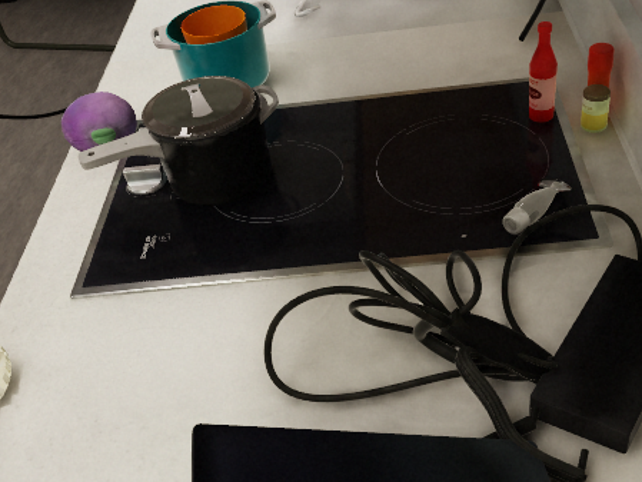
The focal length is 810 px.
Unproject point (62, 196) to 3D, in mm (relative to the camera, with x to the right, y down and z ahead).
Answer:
(-277, -47, 891)

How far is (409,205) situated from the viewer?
0.78 m

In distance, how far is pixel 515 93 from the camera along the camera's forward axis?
2.977 feet

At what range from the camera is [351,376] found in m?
0.64

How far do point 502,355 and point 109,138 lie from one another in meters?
0.53

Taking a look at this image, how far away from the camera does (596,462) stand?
0.54 m

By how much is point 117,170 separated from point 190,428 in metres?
0.38

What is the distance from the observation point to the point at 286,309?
0.59m

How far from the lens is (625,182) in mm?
768

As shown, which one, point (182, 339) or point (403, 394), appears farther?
point (182, 339)

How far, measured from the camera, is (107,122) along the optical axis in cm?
90.9

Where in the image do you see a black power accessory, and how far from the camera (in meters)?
(638, 298), 0.616 meters

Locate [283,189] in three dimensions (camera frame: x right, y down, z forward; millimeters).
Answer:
(-37, -52, 833)

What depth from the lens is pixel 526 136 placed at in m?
0.84

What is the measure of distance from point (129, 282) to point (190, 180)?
12.1 centimetres

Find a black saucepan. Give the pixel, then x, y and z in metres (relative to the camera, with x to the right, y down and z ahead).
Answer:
[192, 176], at (-0.125, -0.062, 0.805)

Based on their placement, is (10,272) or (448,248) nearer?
(448,248)

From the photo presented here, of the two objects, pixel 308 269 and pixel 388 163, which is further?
pixel 388 163

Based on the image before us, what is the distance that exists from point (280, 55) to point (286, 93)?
10.1 cm
